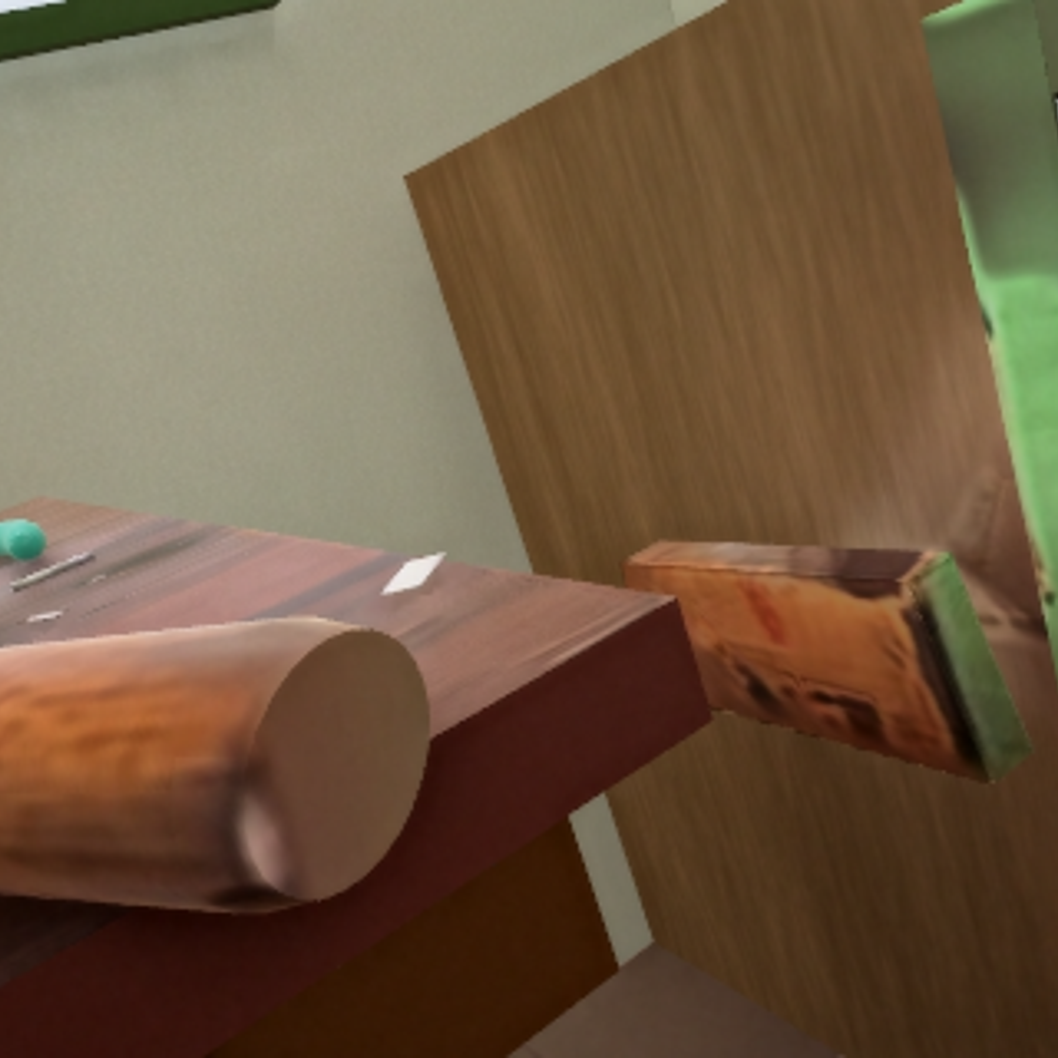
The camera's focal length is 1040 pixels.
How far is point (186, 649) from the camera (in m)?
0.104
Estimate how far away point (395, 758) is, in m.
0.108
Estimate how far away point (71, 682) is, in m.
0.108
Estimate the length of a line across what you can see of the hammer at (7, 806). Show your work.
Real span ≈ 2.8 cm
Endpoints: (5, 895), (13, 648)
Span in pixels = √((13 − 5)² + (895 − 648)²) = 247 px
